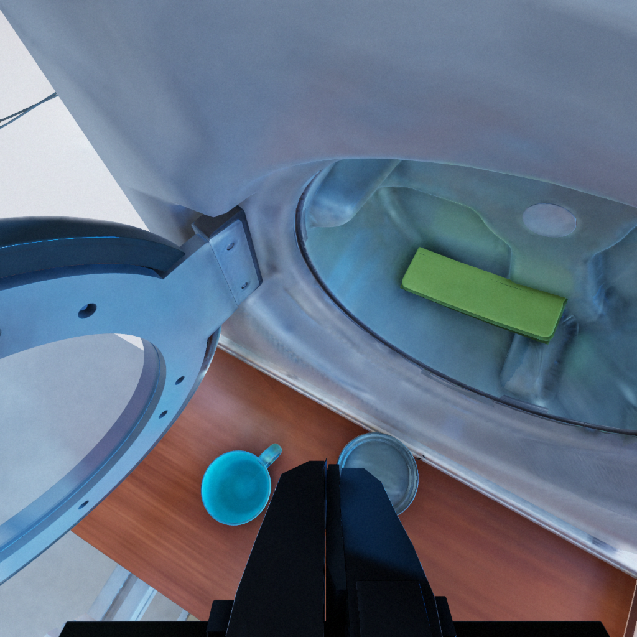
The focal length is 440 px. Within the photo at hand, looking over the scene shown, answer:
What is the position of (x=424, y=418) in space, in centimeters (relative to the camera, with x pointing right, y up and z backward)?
(8.0, -7.6, -33.0)

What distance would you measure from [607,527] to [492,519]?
10.6cm

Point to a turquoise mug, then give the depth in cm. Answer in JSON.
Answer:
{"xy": [247, 488], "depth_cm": 39.1}

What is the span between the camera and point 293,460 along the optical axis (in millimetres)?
401

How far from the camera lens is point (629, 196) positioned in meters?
0.076

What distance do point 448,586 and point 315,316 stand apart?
0.847 feet

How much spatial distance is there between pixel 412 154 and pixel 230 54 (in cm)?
4.5

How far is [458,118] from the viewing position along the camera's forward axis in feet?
0.262

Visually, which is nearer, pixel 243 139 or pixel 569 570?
pixel 243 139

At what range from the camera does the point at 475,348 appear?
0.327 metres

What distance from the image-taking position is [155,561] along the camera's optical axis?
1.221 ft

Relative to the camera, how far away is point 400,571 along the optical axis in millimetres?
81

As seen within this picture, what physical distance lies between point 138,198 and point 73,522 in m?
0.215

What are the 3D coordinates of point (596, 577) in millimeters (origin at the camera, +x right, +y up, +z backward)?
(234, -219, -368)

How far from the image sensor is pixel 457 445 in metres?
0.321

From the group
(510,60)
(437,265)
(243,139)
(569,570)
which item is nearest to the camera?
(510,60)

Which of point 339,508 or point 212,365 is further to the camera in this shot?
point 212,365

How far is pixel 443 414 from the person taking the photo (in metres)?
0.327
